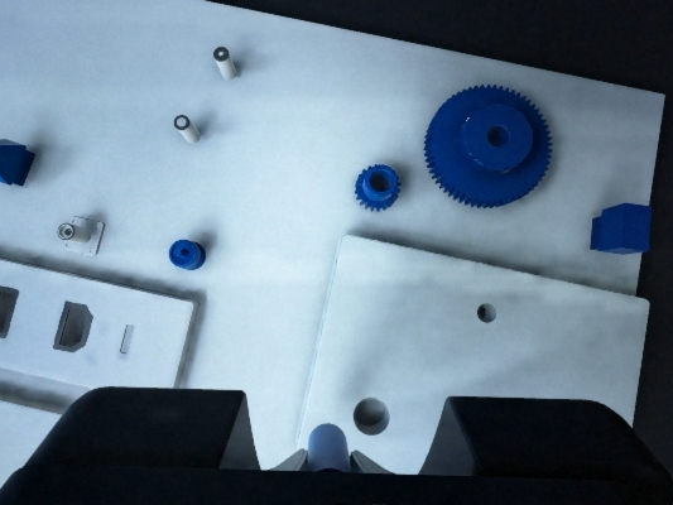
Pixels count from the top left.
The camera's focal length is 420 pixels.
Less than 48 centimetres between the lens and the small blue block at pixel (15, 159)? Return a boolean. true
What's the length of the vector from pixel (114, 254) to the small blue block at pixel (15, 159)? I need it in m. roughly 0.066 metres
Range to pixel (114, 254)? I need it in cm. roughly 21.5 centimetres
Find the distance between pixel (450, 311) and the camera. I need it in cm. roughly 20.3 centimetres
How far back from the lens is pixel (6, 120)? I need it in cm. roughly 22.0 centimetres
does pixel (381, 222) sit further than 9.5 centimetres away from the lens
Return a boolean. true
